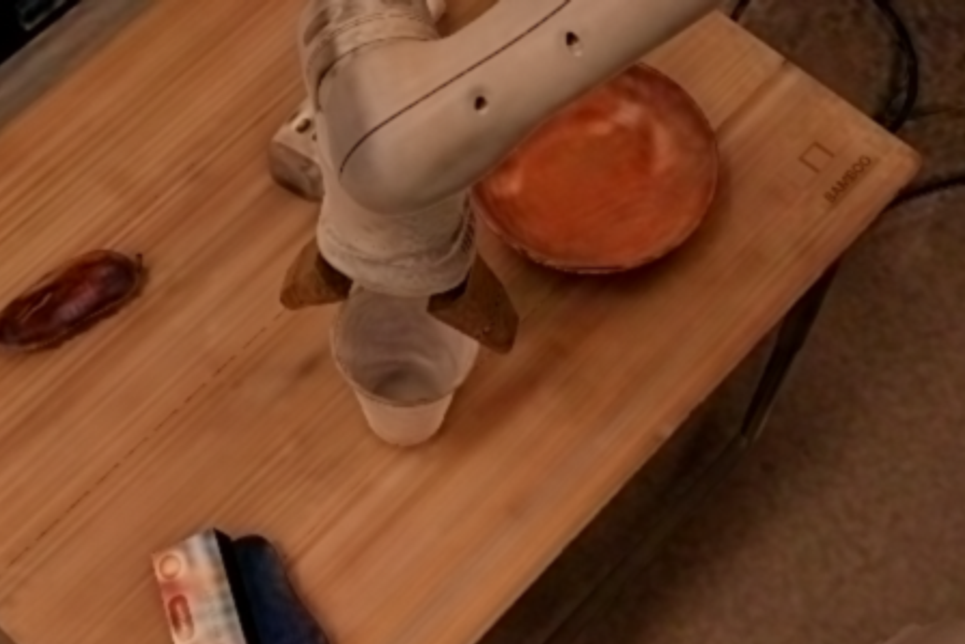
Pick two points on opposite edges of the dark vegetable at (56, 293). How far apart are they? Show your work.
Physical span ≈ 4.7 cm
Opposite edges: (45, 274), (75, 326)
Span in the image = √((75 - 45)² + (326 - 274)²) = 60 px
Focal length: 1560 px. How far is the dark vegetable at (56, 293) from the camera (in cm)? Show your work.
Depth = focal length · physical span / span in the image = 1560 · 4.7 / 60 = 122.2 cm
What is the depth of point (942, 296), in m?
1.755
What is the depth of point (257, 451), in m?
1.214
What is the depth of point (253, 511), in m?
1.194
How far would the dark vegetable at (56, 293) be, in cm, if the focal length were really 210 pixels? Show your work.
Depth = focal length · physical span / span in the image = 210 · 4.7 / 60 = 16.4 cm
